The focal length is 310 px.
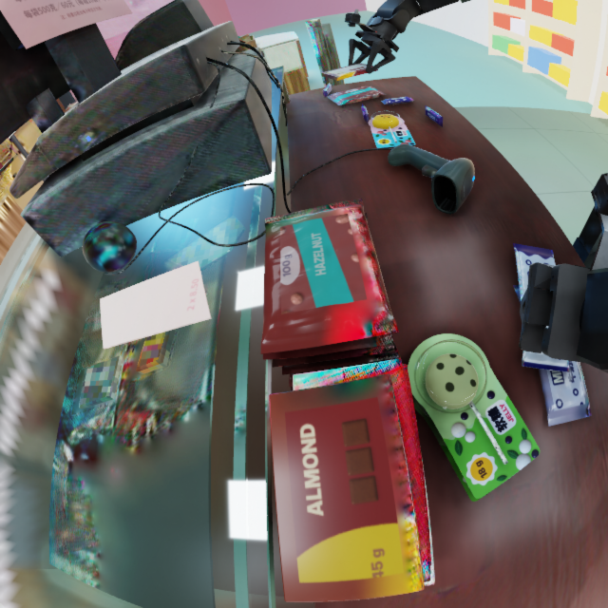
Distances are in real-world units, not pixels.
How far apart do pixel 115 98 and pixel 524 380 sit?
1.751ft

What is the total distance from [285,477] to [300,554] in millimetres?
42

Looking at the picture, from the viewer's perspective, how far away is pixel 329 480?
0.446ft

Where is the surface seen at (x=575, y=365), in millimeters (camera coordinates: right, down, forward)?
(284, 64, 235)

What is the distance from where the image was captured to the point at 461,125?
20.62 inches

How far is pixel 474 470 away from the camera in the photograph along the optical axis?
20.9 centimetres

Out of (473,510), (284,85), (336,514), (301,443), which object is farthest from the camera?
(284,85)

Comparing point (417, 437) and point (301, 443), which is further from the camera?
point (417, 437)

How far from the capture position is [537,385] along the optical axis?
24.7cm

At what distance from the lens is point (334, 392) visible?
161 millimetres

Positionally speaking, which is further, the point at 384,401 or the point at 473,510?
the point at 473,510

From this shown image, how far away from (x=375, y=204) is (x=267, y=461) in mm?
376

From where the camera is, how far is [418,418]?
0.27 m

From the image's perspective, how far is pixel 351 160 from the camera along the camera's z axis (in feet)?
1.69

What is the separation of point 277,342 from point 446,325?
0.656 feet

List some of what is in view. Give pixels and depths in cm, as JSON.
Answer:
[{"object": "hazelnut chocolate packet", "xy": [335, 290], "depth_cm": 20.7}, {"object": "white card", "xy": [178, 298], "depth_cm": 27.2}, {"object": "dark grey barcode scanner", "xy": [446, 183], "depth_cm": 38.0}]

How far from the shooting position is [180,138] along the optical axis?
0.959 ft

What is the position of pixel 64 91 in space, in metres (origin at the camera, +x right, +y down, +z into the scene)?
(-0.367, -0.325, 0.296)
